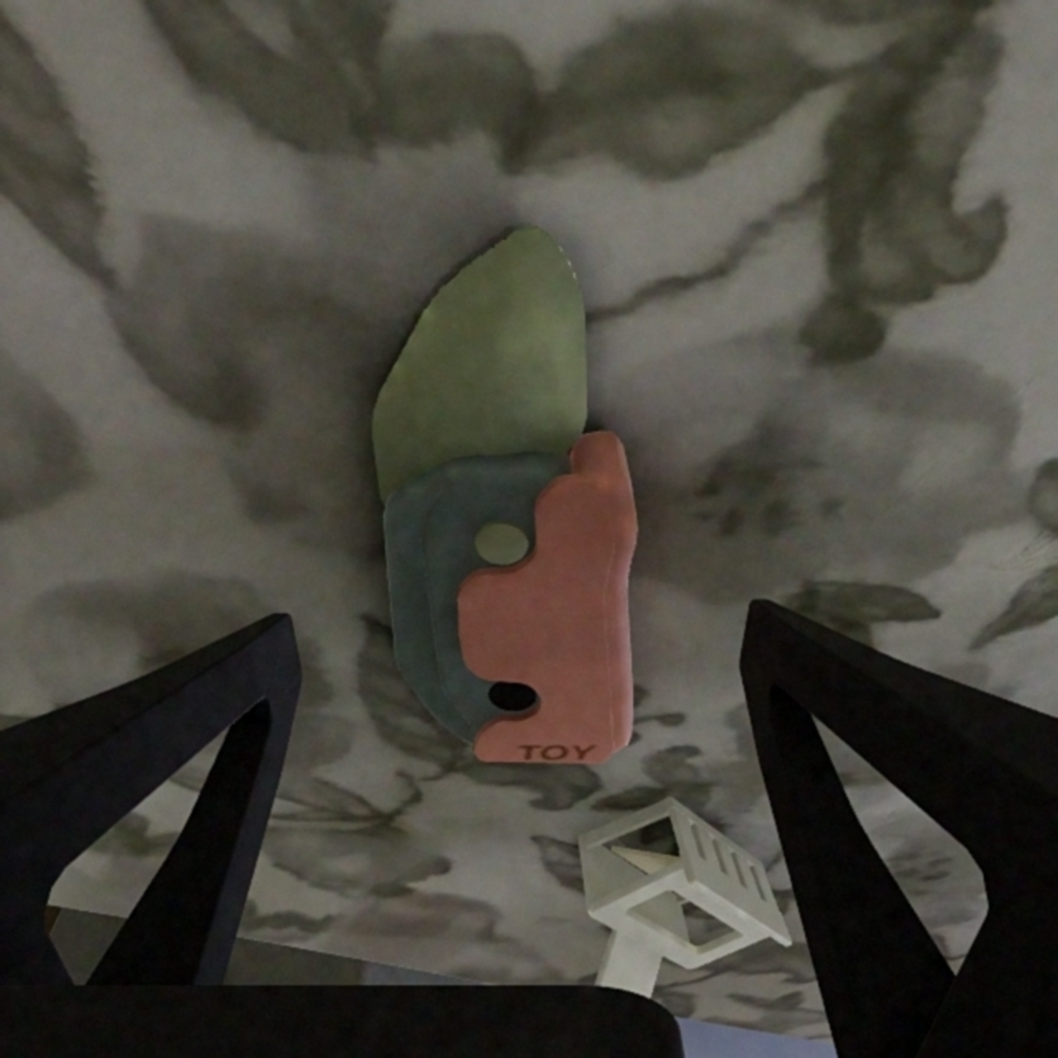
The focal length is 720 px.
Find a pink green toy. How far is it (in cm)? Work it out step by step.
Position in the image: (534, 503)
Opposite edges: (383, 514), (631, 488)
Span in pixels = √((631 − 383)² + (514 − 488)²) = 249 px
Physical span ≈ 4.1 cm
Distance from the camera = focal length × physical span / span in pixels = 720 × 4.1 / 249 = 11.9 cm
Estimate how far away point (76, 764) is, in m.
0.066
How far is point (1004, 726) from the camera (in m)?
0.065
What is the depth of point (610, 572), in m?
0.121
